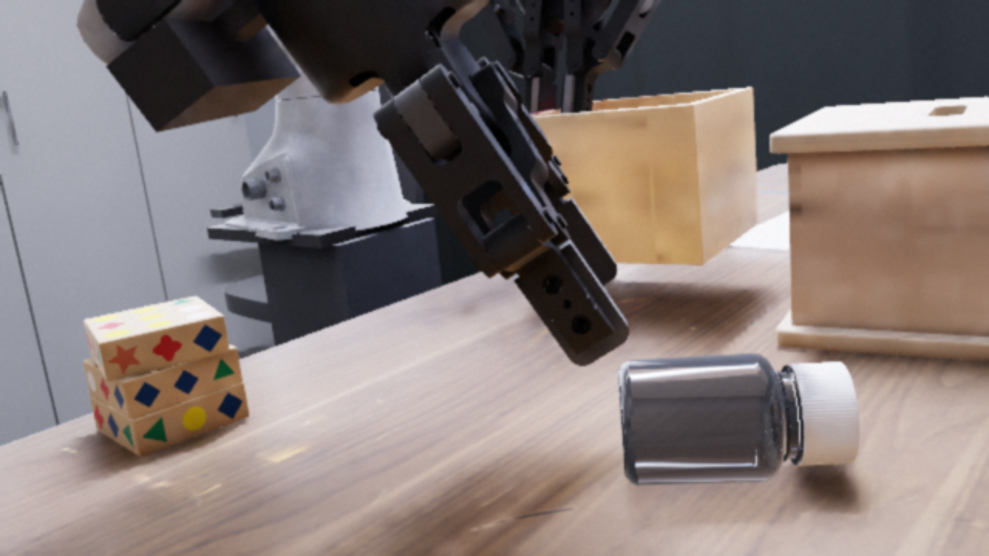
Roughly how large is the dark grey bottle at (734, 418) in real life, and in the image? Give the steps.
True size: about 6.3 cm
Edge pixels: (621, 424), (803, 415)
Apparent size = sqrt((803 - 621)^2 + (424 - 415)^2) = 182 px
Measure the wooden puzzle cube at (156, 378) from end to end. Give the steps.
True size: about 7.5 cm
Edge pixels: (89, 393), (239, 361)
Apparent size = sqrt((239 - 89)^2 + (393 - 361)^2) = 153 px
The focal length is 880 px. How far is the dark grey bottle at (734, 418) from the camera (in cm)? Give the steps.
Distance from the camera = focal length * true size / apparent size = 880 * 6.3 / 182 = 30.5 cm
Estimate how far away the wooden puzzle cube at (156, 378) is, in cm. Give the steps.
Distance from the camera = focal length * true size / apparent size = 880 * 7.5 / 153 = 43.1 cm
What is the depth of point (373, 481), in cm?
35.8
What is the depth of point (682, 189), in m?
0.485
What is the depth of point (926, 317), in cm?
42.8
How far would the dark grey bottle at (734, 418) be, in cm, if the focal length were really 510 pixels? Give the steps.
Distance from the camera = focal length * true size / apparent size = 510 * 6.3 / 182 = 17.7 cm
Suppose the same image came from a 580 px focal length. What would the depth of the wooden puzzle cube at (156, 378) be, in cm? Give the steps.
Distance from the camera = focal length * true size / apparent size = 580 * 7.5 / 153 = 28.4 cm
